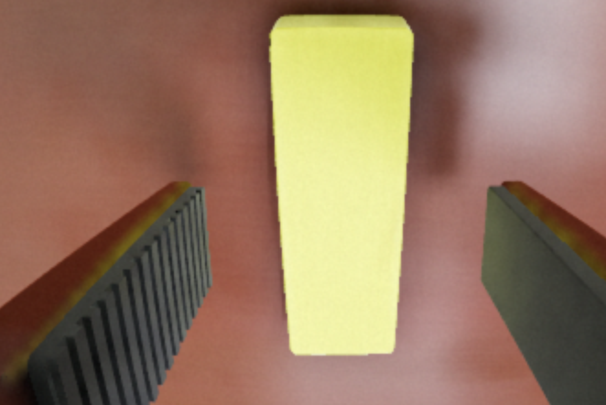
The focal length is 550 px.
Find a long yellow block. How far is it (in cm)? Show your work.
Pixel: (313, 77)
Edges: (276, 184), (404, 184)
Apparent span = 404 - 276 = 128 px
Physical span ≈ 2.8 cm
Distance from the camera = focal length · physical span / apparent span = 550 · 2.8 / 128 = 12.0 cm
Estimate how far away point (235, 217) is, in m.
0.14
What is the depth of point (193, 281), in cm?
9.3
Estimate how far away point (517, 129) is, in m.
0.13
